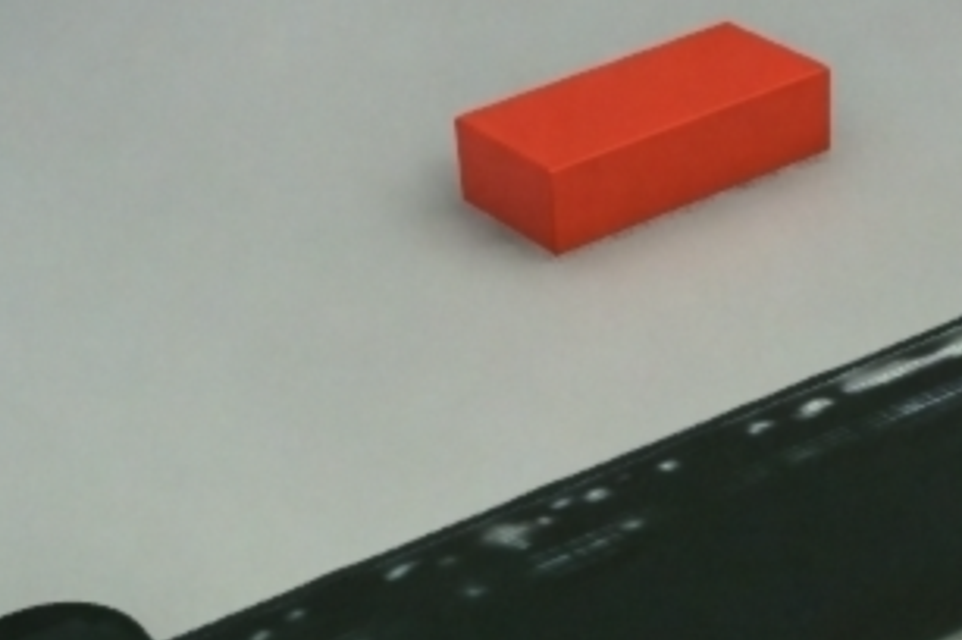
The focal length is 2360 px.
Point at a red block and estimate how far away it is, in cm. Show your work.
Pixel: (571, 167)
Endpoints: (465, 200), (829, 71)
Span in the image = √((829 - 465)² + (200 - 71)²) = 386 px
True span ≈ 5.6 cm
Distance = focal length · true span / span in the image = 2360 · 5.6 / 386 = 34.2 cm
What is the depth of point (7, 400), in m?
0.312
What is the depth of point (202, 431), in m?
0.301
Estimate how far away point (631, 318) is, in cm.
31.6
